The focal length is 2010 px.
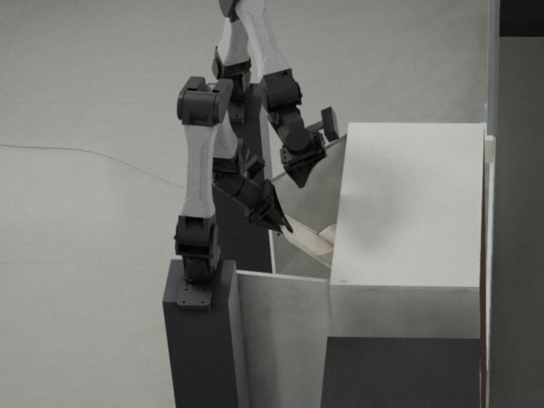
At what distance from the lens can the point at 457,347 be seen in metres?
4.124

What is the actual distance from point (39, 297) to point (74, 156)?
2.202 feet

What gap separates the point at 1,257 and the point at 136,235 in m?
0.396

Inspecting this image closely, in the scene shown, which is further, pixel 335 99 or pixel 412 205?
pixel 335 99

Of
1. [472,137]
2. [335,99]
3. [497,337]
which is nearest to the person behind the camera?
[472,137]

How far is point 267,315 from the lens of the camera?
4.434 meters

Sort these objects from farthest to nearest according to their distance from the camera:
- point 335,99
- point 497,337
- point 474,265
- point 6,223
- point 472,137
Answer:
point 335,99 → point 6,223 → point 497,337 → point 472,137 → point 474,265

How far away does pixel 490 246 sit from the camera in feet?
18.399

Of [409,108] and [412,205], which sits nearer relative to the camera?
[412,205]

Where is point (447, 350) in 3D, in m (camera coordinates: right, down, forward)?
(0.358, 0.301, 4.118)

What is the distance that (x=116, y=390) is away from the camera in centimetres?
538.2

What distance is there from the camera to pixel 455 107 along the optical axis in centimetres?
630.7

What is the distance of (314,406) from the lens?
15.015 ft

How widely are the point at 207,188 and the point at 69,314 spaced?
5.071 ft

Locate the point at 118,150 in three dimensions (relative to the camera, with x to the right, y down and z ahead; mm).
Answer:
(-475, -166, 6241)

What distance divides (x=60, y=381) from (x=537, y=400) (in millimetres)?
1275

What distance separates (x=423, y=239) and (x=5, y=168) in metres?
2.149

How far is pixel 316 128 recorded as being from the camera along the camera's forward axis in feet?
14.551

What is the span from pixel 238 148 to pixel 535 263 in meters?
1.550

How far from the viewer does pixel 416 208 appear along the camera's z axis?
14.734 feet

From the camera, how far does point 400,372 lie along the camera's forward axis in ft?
13.372

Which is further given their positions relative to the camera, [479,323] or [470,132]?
[470,132]

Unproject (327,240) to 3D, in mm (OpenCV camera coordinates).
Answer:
(127, 83, 4586)
